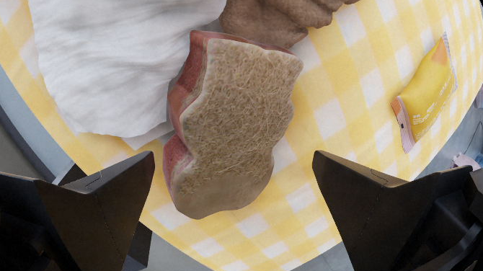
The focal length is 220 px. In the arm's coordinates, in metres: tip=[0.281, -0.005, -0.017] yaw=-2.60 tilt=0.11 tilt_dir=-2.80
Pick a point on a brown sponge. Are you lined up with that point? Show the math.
Brown sponge: pixel (239, 105)
Going straight down, the gripper lands at: (231, 151)
Gap right in the picture ≈ 0.003 m
Gap up in the picture ≈ 0.028 m
Picture right, in the arm's axes = (cos(yaw), sin(yaw)) = (cos(-2.60), sin(-2.60)) = (-0.857, -0.516)
Picture up, in the arm's axes = (-sin(yaw), cos(yaw)) = (0.516, -0.857)
Move = gap right × picture right + gap up × picture up = 0.003 × (-0.857, -0.516) + 0.028 × (0.516, -0.857) = (0.012, -0.026) m
Target = tip + move = (0.281, -0.005) + (0.012, -0.026) = (0.293, -0.031) m
Distance to move = √(0.012² + (-0.026)²) = 0.029 m
Lined up (within 0.02 m)? 0.029 ≥ 0.02, so no
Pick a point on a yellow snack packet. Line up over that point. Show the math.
Yellow snack packet: pixel (417, 112)
Going straight down, the gripper lands at: (231, 151)
Gap right in the picture ≈ 0.191 m
Gap up in the picture ≈ 0.016 m
Picture right, in the arm's axes = (cos(yaw), sin(yaw)) = (cos(-2.60), sin(-2.60)) = (-0.857, -0.516)
Picture up, in the arm's axes = (-sin(yaw), cos(yaw)) = (0.516, -0.857)
Move = gap right × picture right + gap up × picture up = 0.191 × (-0.857, -0.516) + 0.016 × (0.516, -0.857) = (-0.155, -0.112) m
Target = tip + move = (0.281, -0.005) + (-0.155, -0.112) = (0.126, -0.117) m
Distance to move = √((-0.155)² + (-0.112)²) = 0.191 m
Lined up to begin with (within 0.02 m)? 0.191 ≥ 0.02, so no
